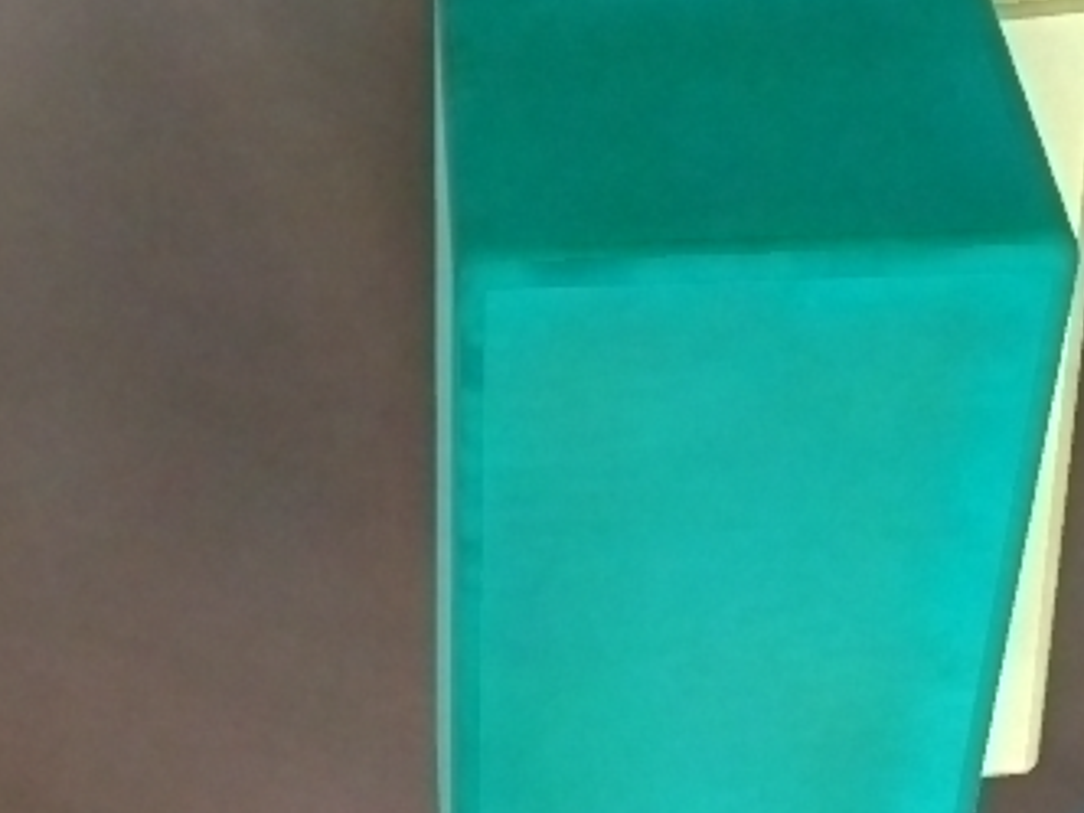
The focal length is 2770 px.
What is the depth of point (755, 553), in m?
0.141
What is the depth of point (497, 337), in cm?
13.2
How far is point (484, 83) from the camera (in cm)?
14.1
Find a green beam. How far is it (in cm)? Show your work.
Pixel: (801, 217)
Endpoints: (437, 509), (1031, 506)
Size in pixels = sqrt((1031 - 437)**2 + (509 - 506)**2) = 594 px
Actual size ~ 2.9 cm
Distance from the camera = focal length * actual size / size in pixels = 2770 * 2.9 / 594 = 13.5 cm
